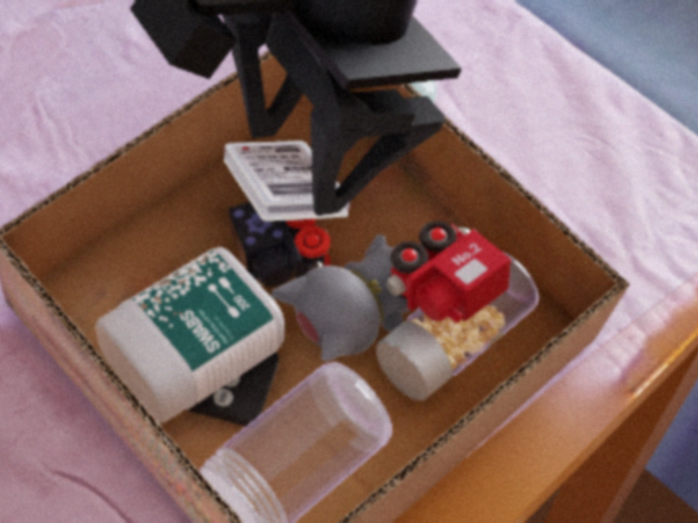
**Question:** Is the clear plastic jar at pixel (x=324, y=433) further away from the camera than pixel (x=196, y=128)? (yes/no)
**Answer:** No.

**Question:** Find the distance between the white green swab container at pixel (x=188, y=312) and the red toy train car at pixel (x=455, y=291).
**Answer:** Approximately 14.2 cm.

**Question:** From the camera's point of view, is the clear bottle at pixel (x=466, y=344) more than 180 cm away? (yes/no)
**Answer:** No.

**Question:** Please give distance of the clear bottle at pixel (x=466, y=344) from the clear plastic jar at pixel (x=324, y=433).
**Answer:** Approximately 10.2 cm.

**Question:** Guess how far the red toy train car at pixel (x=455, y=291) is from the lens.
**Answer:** Approximately 71.5 cm.

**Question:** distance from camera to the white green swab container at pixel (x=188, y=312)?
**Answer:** Approximately 71.2 cm.

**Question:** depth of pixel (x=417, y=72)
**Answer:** Approximately 61.5 cm.

